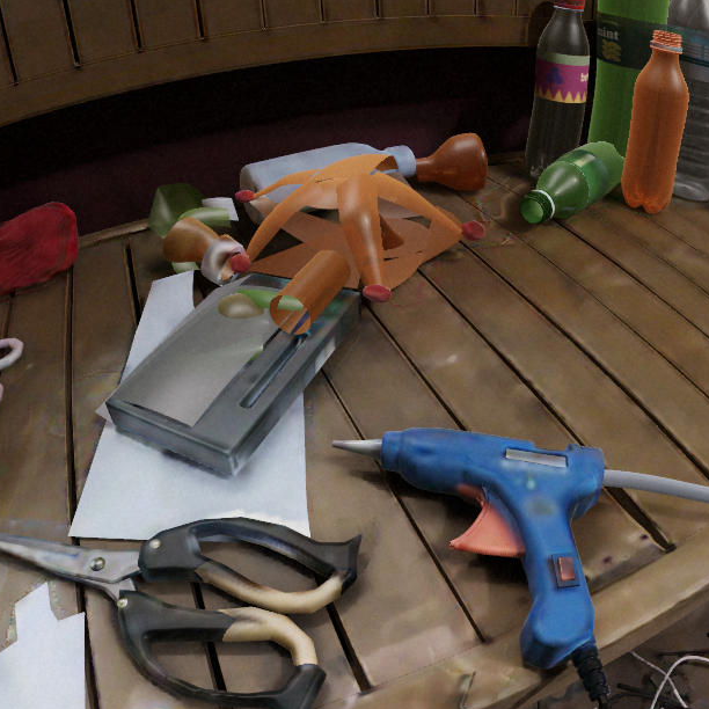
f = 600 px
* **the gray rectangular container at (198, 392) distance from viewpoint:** 0.30 metres
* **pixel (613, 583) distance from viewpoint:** 0.23 metres
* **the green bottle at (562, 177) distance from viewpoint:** 0.48 metres
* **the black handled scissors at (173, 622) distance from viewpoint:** 0.21 metres
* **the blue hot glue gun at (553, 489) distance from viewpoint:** 0.24 metres
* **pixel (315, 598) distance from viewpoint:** 0.22 metres
